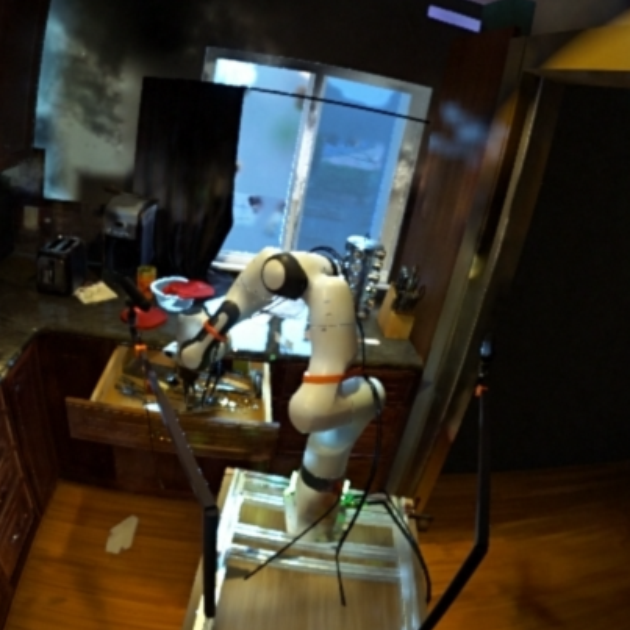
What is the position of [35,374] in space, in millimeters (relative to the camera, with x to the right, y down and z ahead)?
(-1090, 245, 1617)

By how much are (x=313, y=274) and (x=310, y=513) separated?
23.27 inches

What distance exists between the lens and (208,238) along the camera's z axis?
202.3 centimetres

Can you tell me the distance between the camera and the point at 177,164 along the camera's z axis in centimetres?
187.7

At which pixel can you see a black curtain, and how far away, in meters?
(193, 166), 1.907 meters

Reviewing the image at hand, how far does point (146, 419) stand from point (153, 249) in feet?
3.00

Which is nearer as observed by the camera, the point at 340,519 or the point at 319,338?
the point at 319,338

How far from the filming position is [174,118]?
1828mm

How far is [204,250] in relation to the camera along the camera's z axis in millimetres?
2038

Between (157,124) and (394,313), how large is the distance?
127.7 cm

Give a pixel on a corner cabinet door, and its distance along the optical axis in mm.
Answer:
[36, 451], 1641 mm

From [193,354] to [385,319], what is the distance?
0.95m

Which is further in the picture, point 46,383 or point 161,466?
point 161,466

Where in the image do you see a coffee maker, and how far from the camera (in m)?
(132, 252), 1.907 m

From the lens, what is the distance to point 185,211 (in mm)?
1990

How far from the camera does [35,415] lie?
1.62m

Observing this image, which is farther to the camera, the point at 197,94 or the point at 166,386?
the point at 197,94

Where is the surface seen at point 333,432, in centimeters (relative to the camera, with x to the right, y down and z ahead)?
(4.5, 28.9, 114.0)

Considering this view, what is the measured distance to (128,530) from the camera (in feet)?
6.07

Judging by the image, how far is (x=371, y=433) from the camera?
1943 millimetres

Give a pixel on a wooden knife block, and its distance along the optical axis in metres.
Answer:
(405, 294), 1.856 metres
